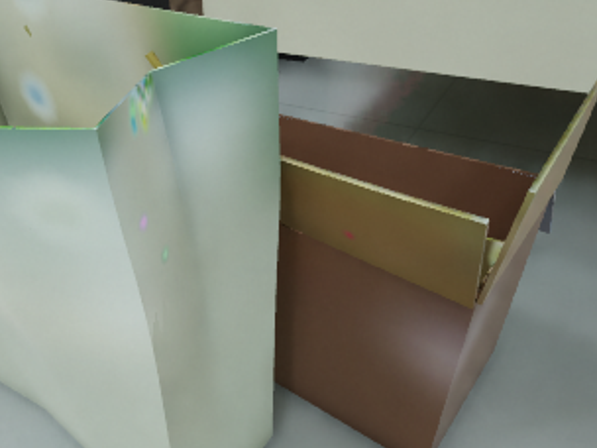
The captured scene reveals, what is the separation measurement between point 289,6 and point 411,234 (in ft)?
1.132

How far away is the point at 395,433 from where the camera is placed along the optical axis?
16.74 inches

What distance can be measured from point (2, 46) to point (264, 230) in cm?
25.0

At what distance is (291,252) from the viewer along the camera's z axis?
1.270 ft

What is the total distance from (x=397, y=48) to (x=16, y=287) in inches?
16.03

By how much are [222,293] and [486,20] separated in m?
0.331

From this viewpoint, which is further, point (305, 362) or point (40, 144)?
point (305, 362)

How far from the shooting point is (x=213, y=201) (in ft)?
0.939

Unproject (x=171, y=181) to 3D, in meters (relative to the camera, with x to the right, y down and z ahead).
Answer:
(-0.062, -0.020, 0.260)

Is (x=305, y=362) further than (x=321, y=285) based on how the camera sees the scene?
Yes

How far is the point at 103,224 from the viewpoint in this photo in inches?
8.42

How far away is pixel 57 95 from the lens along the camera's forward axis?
0.382 meters

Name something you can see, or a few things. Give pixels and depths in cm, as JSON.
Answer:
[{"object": "brown cardboard box", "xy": [399, 368], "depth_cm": 38.5}]

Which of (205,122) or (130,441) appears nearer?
(205,122)

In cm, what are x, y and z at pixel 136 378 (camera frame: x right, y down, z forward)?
(-8.8, 8.4, 28.2)

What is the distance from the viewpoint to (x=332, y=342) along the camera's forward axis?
0.413 meters

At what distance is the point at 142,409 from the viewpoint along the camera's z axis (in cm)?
29.9

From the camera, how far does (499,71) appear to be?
509mm
